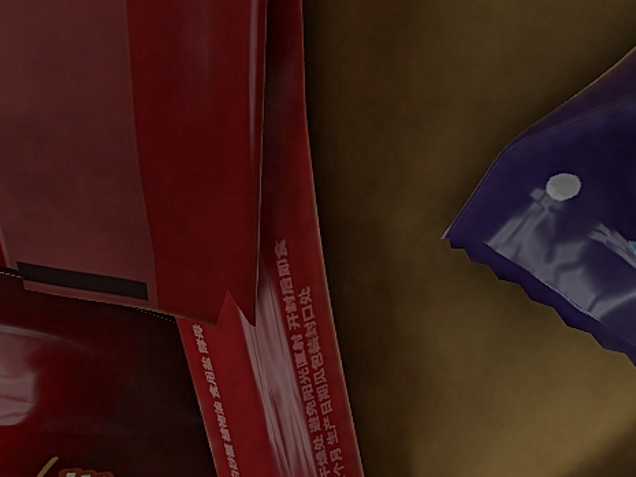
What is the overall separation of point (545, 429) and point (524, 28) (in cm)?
5.2

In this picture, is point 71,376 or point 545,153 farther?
point 71,376

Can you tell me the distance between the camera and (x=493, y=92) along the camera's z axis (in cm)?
7.0

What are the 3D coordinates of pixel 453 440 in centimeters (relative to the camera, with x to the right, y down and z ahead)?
(1.8, 2.7, 9.1)

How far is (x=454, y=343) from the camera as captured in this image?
8.4 centimetres

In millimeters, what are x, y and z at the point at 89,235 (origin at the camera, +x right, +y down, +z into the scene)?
(-22, 0, 66)

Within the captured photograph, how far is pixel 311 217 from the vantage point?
0.067 metres

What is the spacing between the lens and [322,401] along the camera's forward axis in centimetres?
7.2

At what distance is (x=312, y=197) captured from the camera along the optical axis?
6.6cm

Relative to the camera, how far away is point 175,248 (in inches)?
2.53

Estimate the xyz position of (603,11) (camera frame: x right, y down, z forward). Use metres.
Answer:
(0.028, -0.022, 0.066)

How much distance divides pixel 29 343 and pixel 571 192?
0.058 m

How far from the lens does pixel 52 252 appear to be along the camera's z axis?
0.224 ft

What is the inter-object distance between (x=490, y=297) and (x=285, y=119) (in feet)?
0.115

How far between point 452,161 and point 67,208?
39 mm

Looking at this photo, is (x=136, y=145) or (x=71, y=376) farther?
(x=71, y=376)

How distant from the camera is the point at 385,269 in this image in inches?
3.16

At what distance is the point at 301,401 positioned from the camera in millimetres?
71

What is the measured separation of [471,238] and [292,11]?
26mm
